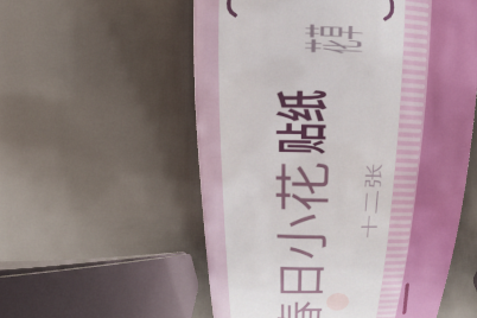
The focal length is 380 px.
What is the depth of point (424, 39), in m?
0.07
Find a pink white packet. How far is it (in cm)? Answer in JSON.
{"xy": [389, 70], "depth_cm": 7.6}
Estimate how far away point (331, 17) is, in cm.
7.1
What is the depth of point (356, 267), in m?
0.09
